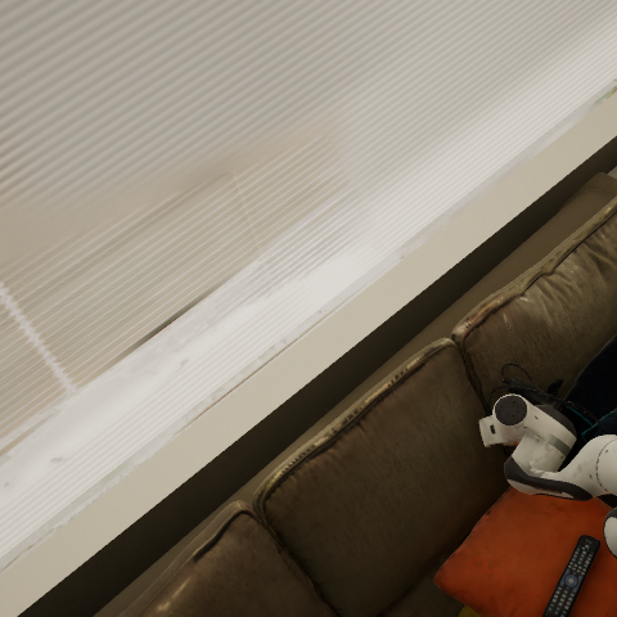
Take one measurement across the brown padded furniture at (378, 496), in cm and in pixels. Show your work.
Actual span ≈ 57.3 cm
Opposite edges: (300, 562), (484, 409)
Span in pixels = sqrt((484 - 300)^2 + (562 - 409)^2) = 239 px
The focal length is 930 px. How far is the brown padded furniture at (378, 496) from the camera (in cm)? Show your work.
Depth = focal length * actual span / span in pixels = 930 * 57.3 / 239 = 223.0 cm
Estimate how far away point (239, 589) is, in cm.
196.9
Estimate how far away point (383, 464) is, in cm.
210.0
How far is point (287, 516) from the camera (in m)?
2.045
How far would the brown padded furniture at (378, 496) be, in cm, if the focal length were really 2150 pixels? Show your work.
Depth = focal length * actual span / span in pixels = 2150 * 57.3 / 239 = 515.5 cm
